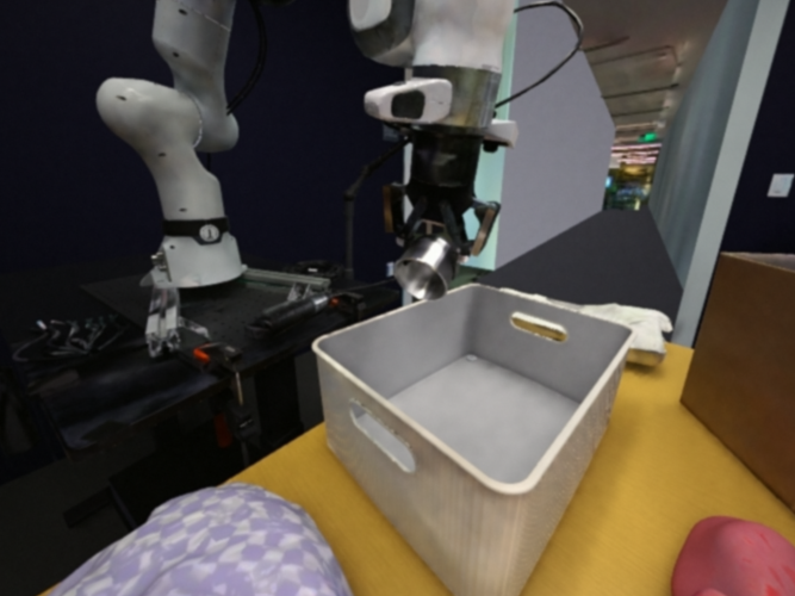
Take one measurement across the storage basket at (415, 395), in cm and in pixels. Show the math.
Physical span ≈ 31.6 cm
Edge pixels: (321, 395), (581, 479)
Span in pixels = √((581 - 321)² + (479 - 395)²) = 273 px
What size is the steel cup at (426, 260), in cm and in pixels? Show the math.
Physical span ≈ 8.9 cm
Edge pixels: (414, 296), (435, 234)
Span in pixels = √((435 - 414)² + (296 - 234)²) = 65 px
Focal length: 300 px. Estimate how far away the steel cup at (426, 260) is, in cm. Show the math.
Distance from the camera = focal length × physical span / span in pixels = 300 × 8.9 / 65 = 41.1 cm
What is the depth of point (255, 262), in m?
1.043
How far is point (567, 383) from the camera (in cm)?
53.3
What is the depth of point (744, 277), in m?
0.425
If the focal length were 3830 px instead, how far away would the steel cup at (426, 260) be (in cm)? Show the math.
Distance from the camera = focal length × physical span / span in pixels = 3830 × 8.9 / 65 = 524.4 cm
